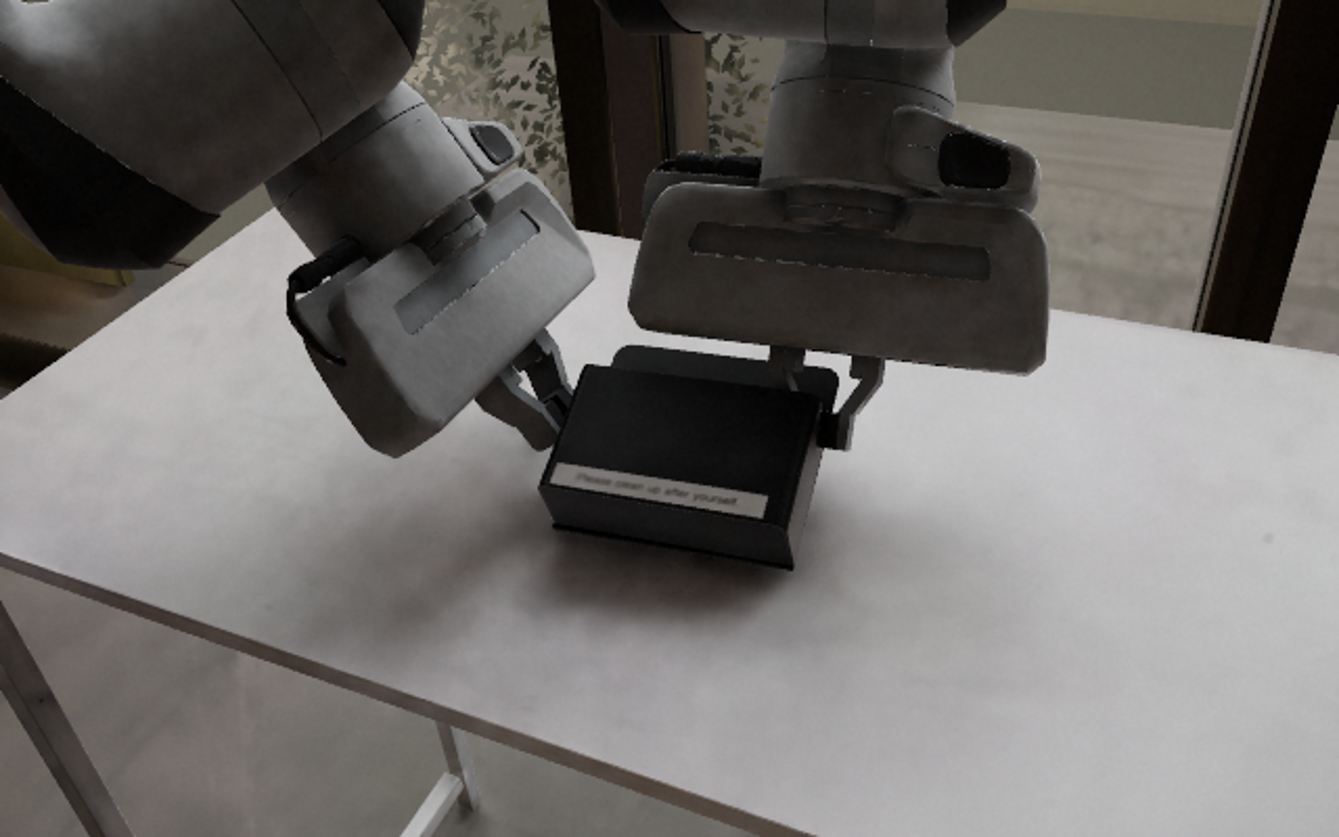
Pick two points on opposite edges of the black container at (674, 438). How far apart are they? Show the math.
Real span ≈ 12.5 cm
Opposite edges: (560, 426), (817, 470)
Span in pixels = √((817 - 560)² + (470 - 426)²) = 261 px
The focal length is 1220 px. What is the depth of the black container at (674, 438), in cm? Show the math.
Distance from the camera = focal length · real span / span in pixels = 1220 · 12.5 / 261 = 58.4 cm
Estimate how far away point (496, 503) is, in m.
0.633
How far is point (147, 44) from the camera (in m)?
0.435
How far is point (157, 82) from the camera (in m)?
0.437
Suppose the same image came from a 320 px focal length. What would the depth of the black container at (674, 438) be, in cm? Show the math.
Distance from the camera = focal length · real span / span in pixels = 320 · 12.5 / 261 = 15.3 cm
